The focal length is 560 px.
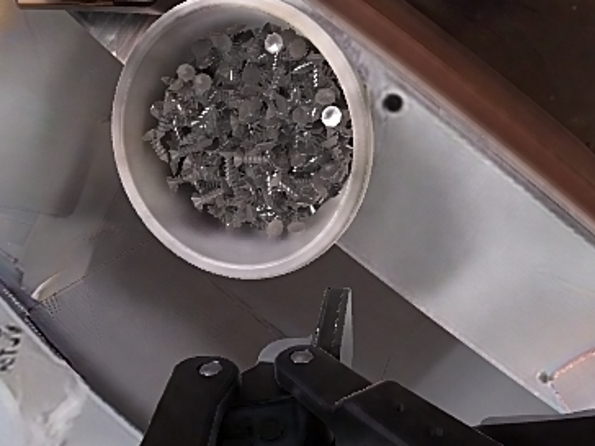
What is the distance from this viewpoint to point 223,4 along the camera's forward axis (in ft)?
0.652

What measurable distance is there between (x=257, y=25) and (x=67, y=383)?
0.250 meters

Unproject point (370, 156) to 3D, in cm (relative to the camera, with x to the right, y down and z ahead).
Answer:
(2.6, -2.4, 19.7)

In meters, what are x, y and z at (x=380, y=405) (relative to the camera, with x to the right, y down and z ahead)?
(0.013, 0.030, 0.088)

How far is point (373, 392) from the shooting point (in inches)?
3.63

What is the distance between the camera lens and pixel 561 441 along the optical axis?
0.267 ft

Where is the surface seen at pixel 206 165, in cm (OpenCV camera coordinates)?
(-4.0, -2.5, 24.3)

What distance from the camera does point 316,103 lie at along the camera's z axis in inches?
8.23

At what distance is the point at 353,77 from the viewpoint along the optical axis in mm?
190

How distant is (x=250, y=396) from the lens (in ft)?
0.361

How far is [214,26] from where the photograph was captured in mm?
226

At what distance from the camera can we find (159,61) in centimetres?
22.9

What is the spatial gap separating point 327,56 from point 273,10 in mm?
27

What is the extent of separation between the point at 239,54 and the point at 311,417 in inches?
6.34

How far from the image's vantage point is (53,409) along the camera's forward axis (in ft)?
1.013
